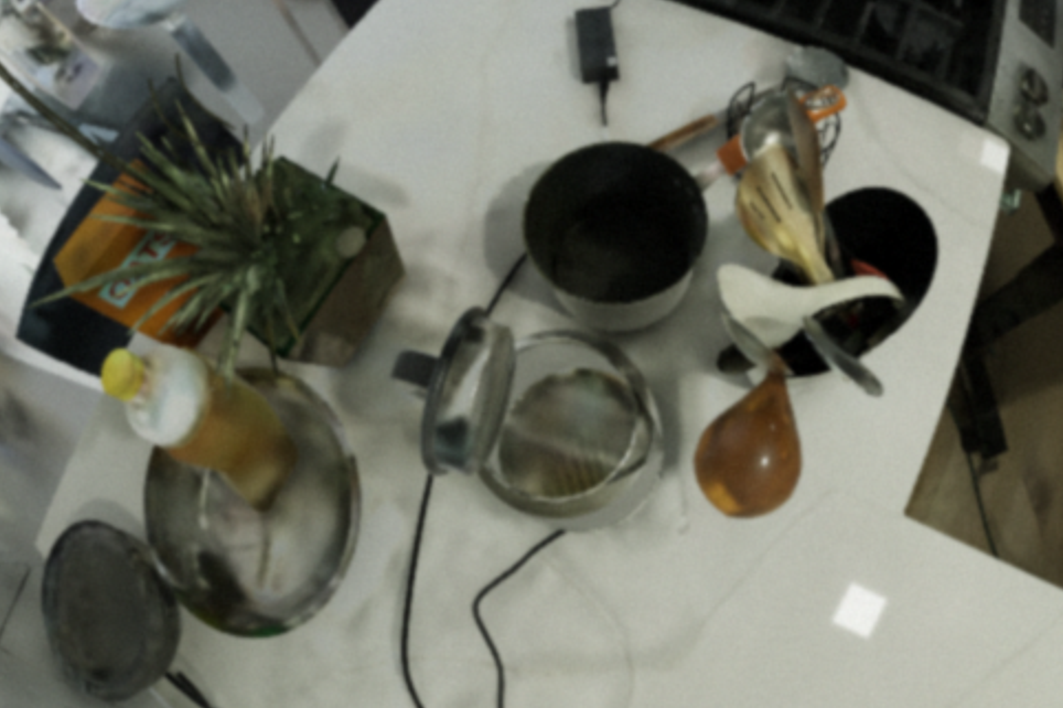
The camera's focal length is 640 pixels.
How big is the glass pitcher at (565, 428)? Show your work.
Physical size ≈ 21.1 cm
Edges: (399, 354), (661, 471)
Size in the image = √((661 - 399)² + (471 - 354)²) = 287 px
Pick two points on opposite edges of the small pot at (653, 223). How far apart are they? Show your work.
Physical size ≈ 17.0 cm
Edges: (522, 242), (707, 230)
Size in the image = √((707 - 522)² + (242 - 230)²) = 185 px
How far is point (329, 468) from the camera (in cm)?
60.1
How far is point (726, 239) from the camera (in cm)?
67.4
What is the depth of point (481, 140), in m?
0.756
